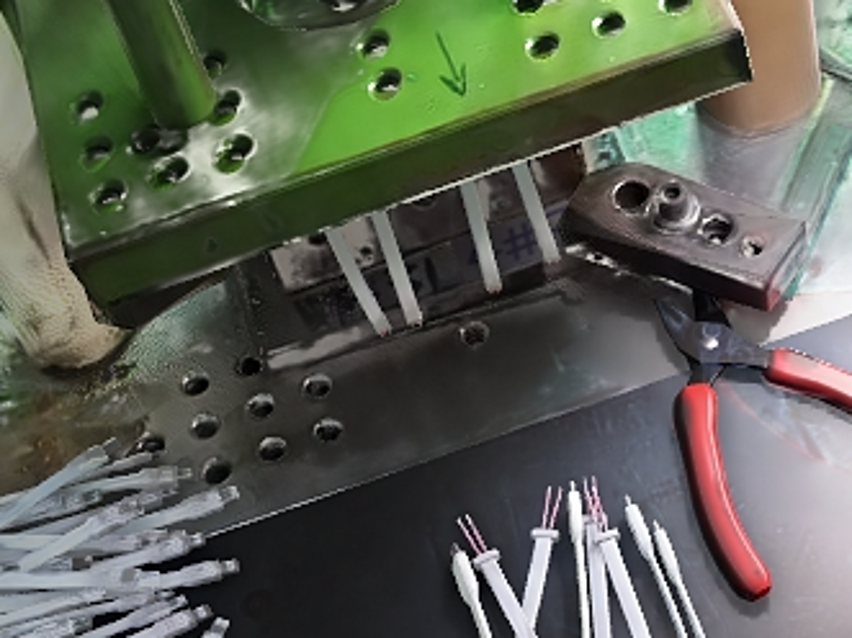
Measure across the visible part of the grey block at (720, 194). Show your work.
True span ≈ 9.3 cm
Edge pixels: (615, 163), (823, 224)
Span in pixels = √((823 − 615)² + (224 − 163)²) = 217 px
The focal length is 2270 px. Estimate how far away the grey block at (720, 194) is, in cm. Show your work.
Distance = focal length × true span / span in pixels = 2270 × 9.3 / 217 = 97.3 cm
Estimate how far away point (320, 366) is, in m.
0.98
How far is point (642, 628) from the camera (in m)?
0.88
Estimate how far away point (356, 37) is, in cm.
86.5
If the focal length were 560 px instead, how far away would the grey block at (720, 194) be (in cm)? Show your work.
Distance = focal length × true span / span in pixels = 560 × 9.3 / 217 = 24.0 cm
